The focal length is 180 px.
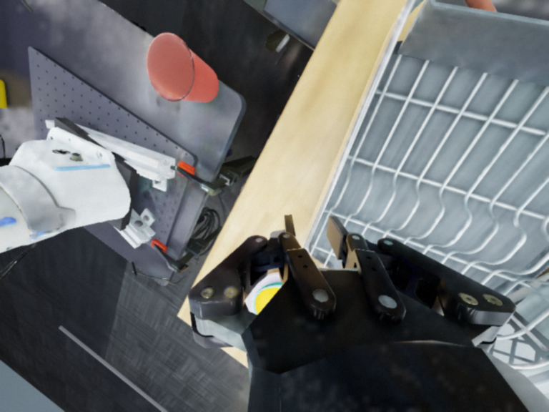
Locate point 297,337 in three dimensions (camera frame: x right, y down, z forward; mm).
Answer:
(8, 45, 62)

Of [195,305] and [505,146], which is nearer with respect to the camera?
[195,305]

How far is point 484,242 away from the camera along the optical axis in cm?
22.8

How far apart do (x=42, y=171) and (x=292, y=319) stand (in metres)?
0.450

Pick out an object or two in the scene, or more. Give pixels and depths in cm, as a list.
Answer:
- red cup [171, 61]: 28.7 cm

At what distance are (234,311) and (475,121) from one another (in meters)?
0.335

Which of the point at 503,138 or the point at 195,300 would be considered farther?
the point at 503,138

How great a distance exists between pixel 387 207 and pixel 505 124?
0.507 feet

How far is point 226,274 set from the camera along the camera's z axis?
0.088m

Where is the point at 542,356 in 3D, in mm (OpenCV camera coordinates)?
(365, 205, 249)

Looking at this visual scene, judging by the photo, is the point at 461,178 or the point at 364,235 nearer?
the point at 461,178

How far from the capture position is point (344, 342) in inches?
2.38

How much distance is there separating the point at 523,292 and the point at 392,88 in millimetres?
392

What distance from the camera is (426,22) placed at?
142 millimetres

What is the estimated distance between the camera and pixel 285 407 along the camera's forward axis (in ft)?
0.124

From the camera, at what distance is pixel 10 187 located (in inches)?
10.03

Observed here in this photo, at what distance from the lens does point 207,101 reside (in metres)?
0.335

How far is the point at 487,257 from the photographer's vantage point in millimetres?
279
